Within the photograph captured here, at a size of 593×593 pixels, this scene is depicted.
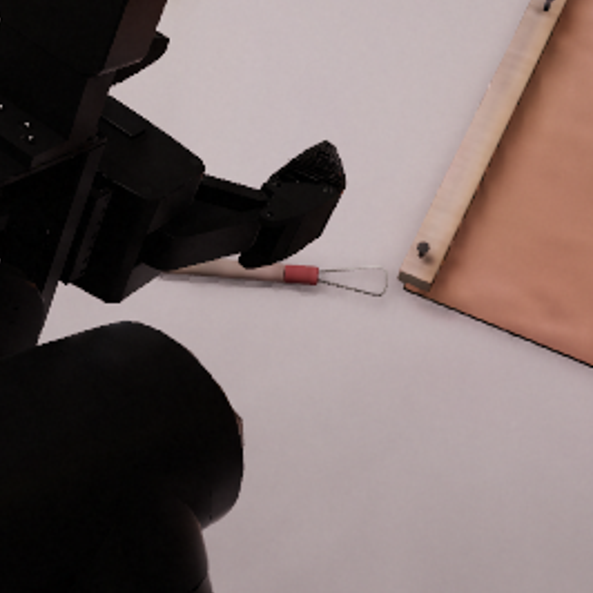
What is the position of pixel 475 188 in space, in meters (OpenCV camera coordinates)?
(0.119, -0.072, 0.880)

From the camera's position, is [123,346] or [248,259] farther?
[248,259]

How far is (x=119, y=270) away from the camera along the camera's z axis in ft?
1.65

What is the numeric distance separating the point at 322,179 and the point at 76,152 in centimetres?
15.5

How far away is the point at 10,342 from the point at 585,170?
22.18 inches

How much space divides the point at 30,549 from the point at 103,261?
180 millimetres

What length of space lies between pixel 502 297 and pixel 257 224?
36.5 centimetres

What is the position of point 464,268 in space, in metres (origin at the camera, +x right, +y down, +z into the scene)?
(0.111, -0.018, 0.874)

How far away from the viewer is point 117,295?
0.51m

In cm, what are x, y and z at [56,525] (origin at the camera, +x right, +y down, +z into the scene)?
(-6.5, 6.2, 35.0)

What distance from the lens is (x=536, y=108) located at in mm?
922

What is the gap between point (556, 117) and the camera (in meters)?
0.92

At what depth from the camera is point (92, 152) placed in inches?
17.79

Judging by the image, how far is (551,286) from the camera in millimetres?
870

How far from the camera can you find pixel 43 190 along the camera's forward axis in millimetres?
476

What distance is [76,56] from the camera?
41.7 centimetres

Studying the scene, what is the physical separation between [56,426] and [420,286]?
527 mm

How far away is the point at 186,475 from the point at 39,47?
0.15 meters

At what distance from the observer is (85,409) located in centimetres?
36.9
